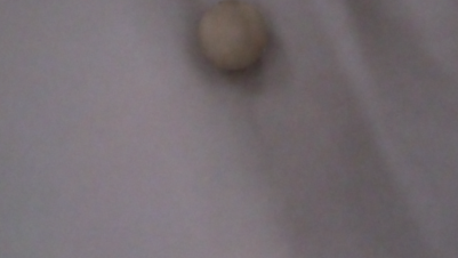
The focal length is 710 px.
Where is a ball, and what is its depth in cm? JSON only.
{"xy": [219, 39], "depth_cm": 39.2}
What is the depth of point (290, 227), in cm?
40.6
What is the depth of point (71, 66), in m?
0.426
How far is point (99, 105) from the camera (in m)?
0.421
